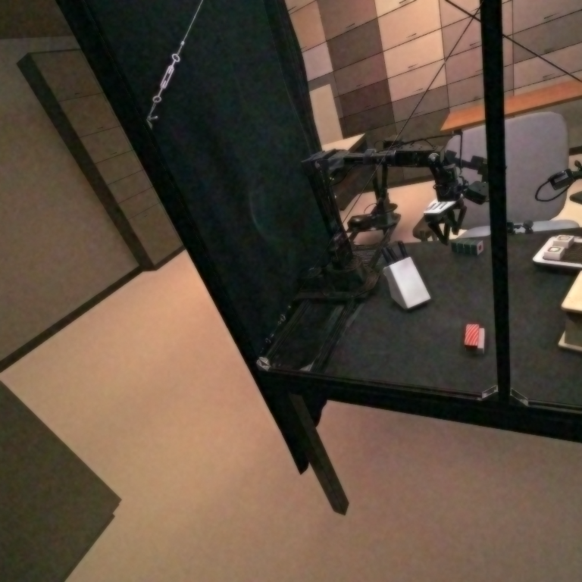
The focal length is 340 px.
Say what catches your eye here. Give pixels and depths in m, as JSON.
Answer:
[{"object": "white block", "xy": [405, 275], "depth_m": 0.991}]

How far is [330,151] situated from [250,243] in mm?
353

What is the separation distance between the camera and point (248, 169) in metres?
1.008

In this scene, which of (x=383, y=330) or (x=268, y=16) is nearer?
(x=383, y=330)

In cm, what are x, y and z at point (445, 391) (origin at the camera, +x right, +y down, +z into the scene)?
(32.5, 21.2, 72.1)

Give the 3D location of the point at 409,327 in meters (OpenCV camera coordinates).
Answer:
(0.328, 0.102, 0.946)

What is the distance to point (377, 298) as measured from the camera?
111.6cm

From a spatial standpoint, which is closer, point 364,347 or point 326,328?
point 364,347

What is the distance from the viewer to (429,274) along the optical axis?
1132 millimetres

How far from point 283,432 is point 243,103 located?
1.012 metres

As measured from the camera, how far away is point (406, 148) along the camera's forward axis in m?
0.858

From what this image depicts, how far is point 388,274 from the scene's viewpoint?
40.51 inches

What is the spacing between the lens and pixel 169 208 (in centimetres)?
75.2

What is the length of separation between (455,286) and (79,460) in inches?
65.81

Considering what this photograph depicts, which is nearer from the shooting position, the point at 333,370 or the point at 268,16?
the point at 333,370

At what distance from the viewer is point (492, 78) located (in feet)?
1.302

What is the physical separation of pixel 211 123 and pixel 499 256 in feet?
2.346

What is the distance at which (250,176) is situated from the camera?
1.027 meters
